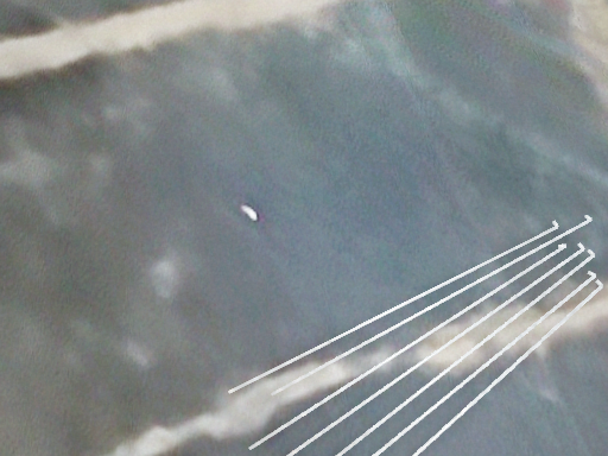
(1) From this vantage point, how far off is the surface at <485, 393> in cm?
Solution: 48.0 centimeters.
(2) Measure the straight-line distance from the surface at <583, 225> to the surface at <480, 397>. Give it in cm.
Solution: 15.8 centimeters.
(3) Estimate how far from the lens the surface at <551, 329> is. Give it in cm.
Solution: 49.9 centimeters.
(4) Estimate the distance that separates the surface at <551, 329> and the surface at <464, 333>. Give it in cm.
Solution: 6.0 centimeters.
